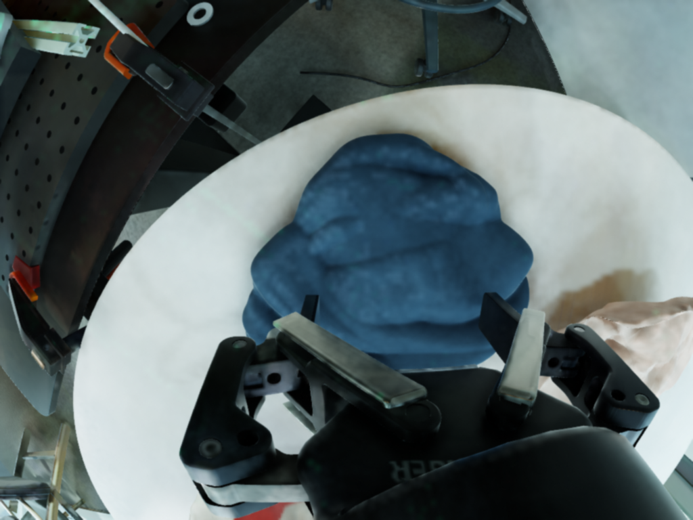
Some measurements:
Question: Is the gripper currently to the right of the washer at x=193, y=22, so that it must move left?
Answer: yes

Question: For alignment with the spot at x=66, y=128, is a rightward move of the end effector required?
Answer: no

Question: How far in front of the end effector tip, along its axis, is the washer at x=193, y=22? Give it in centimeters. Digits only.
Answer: 4.5

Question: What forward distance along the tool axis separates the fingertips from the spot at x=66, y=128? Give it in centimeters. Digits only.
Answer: 2.4

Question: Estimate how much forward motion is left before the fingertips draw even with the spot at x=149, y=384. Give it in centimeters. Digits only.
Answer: 1.4

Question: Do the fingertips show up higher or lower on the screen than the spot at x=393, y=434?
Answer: higher

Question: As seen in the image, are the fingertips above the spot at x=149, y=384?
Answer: yes

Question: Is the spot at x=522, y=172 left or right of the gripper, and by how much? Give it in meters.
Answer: 0.087 right

